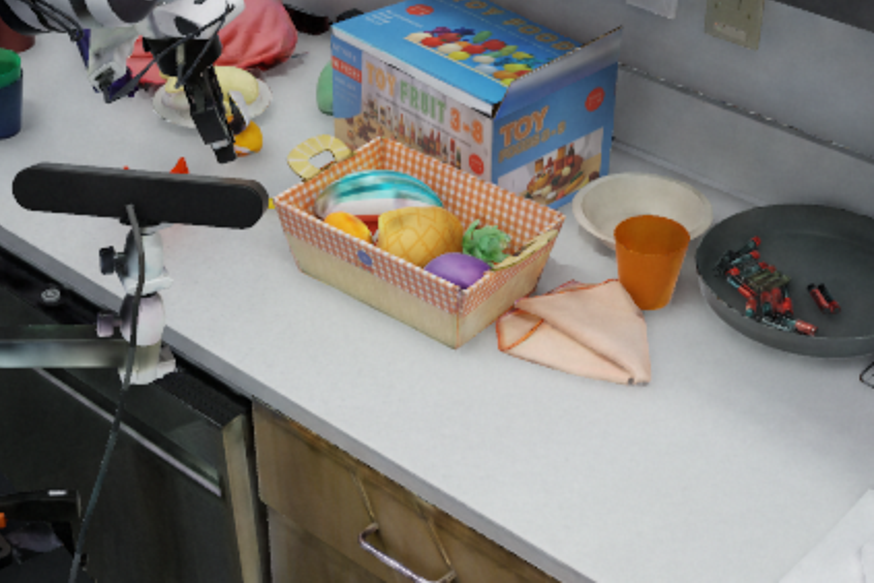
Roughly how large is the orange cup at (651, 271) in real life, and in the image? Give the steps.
Actual size ≈ 10.3 cm
Endpoints: (651, 215), (651, 309)
Size in pixels = 309 - 215 = 94 px
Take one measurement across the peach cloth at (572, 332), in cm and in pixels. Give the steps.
Actual size ≈ 15.7 cm
Endpoints: (496, 332), (646, 332)
Size in pixels = 646 - 496 = 150 px
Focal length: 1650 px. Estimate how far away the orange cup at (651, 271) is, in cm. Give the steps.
Distance = focal length × actual size / size in pixels = 1650 × 10.3 / 94 = 180.8 cm
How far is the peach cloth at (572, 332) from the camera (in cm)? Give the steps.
Distance = focal length × actual size / size in pixels = 1650 × 15.7 / 150 = 172.7 cm
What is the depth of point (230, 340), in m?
1.749
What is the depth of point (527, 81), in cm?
178.5
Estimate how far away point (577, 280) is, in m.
1.821
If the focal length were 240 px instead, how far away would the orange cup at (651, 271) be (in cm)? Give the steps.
Distance = focal length × actual size / size in pixels = 240 × 10.3 / 94 = 26.3 cm
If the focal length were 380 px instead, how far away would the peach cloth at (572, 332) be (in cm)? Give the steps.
Distance = focal length × actual size / size in pixels = 380 × 15.7 / 150 = 39.8 cm
